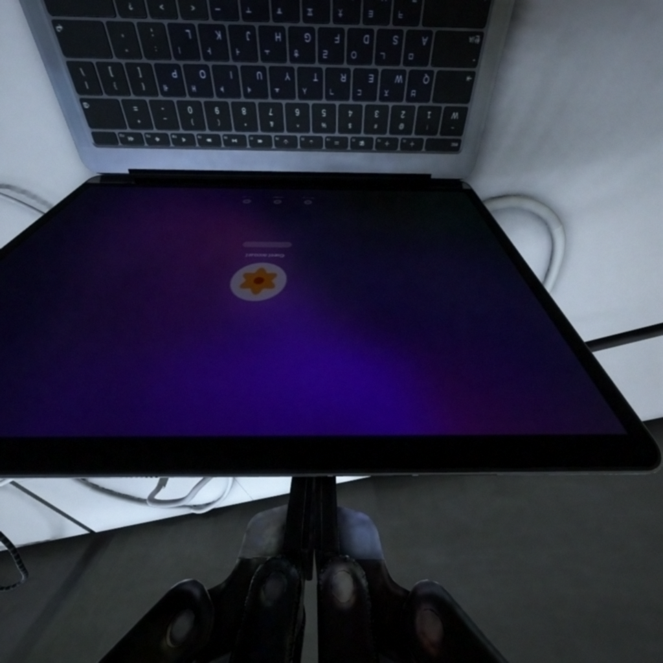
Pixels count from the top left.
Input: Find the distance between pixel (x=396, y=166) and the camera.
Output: Roughly 194 mm.
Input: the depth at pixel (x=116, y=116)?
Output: Roughly 177 mm.
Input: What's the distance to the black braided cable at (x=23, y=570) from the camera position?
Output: Roughly 406 mm.
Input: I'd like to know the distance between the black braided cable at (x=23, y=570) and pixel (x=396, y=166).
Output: Roughly 792 mm.
